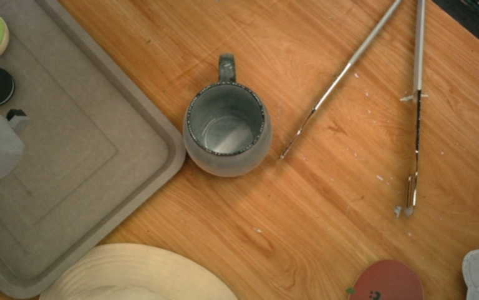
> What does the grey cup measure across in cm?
Measured across, the grey cup comes to 9.2 centimeters.
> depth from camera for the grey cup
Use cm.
The grey cup has a depth from the camera of 67.4 centimeters.
